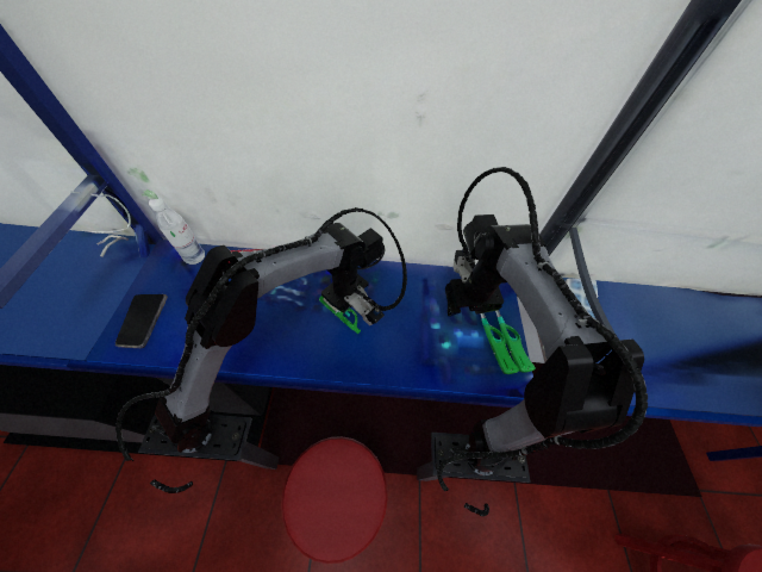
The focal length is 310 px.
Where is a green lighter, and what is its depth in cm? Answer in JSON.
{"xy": [522, 356], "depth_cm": 81.0}
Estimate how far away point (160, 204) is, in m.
0.756
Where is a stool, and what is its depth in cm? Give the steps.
Location: (333, 516)
Edge pixels: (287, 476), (381, 524)
Size in pixels = √((381 - 287)² + (524 - 476)²) = 106 px
Actual size ≈ 29.3 cm
Depth = focal length · actual size / size in pixels = 310 · 29.3 / 106 = 85.7 cm
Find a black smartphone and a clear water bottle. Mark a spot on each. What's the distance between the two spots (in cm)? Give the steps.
Black smartphone: at (145, 317), depth ≈ 80.9 cm
Clear water bottle: at (180, 235), depth ≈ 82.7 cm
Gap across the image ≈ 22.9 cm
Depth gap = 82.7 - 80.9 = 1.8 cm
Total distance = √(gap across the image² + depth gap²) = √(22.9² + 1.8²) = 23.0 cm
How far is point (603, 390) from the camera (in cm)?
37.3
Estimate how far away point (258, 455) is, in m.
1.041
